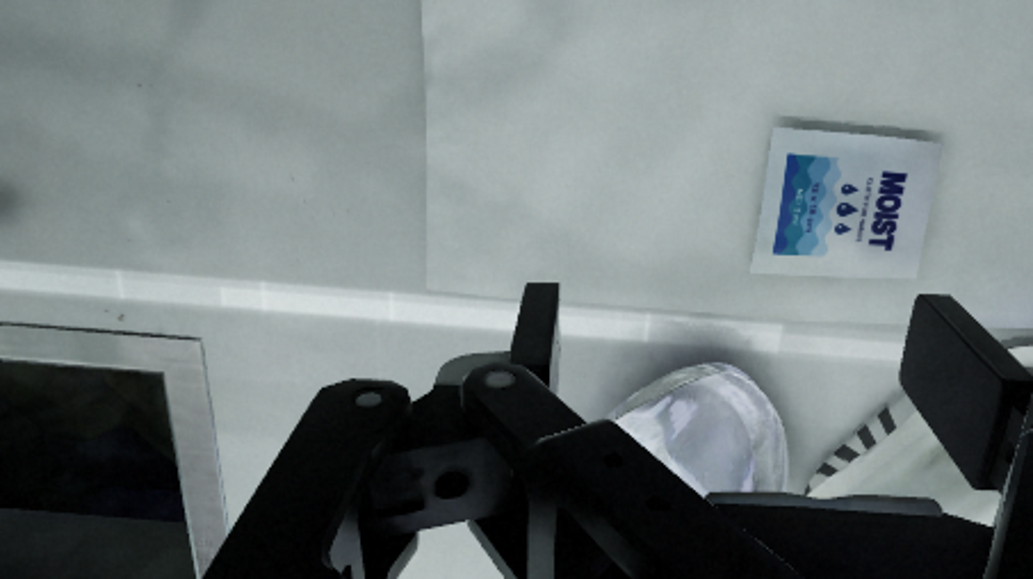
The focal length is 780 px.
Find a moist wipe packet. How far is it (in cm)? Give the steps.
Position in the image: (840, 183)
Edges: (761, 198), (928, 215)
Span in the image = √((928 - 761)² + (215 - 198)²) = 168 px
Physical span ≈ 5.8 cm
Depth = focal length × physical span / span in the image = 780 × 5.8 / 168 = 26.9 cm
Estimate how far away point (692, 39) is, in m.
0.25
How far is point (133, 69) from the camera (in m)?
0.26
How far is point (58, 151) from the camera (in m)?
0.27
